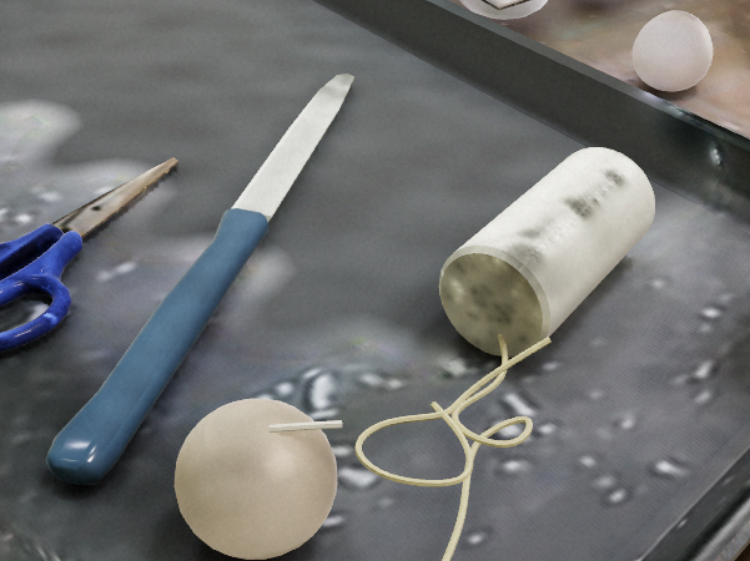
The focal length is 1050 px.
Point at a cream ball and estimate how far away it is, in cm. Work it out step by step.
Location: (265, 491)
Endpoints: (174, 472), (336, 485)
Apparent span = sqrt((336 - 174)^2 + (485 - 472)^2) = 163 px
Real span: about 3.3 cm
Distance = focal length * real span / apparent span = 1050 * 3.3 / 163 = 21.3 cm
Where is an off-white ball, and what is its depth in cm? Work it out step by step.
Location: (662, 56)
Endpoints: (632, 51), (712, 51)
Apparent span = 712 - 632 = 80 px
Real span: about 3.2 cm
Distance = focal length * real span / apparent span = 1050 * 3.2 / 80 = 42.0 cm
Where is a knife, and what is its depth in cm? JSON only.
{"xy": [119, 393], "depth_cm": 25.2}
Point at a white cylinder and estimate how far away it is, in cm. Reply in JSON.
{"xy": [498, 268], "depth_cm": 27.0}
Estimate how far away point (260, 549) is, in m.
0.214
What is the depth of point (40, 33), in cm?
43.6
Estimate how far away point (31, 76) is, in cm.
40.4
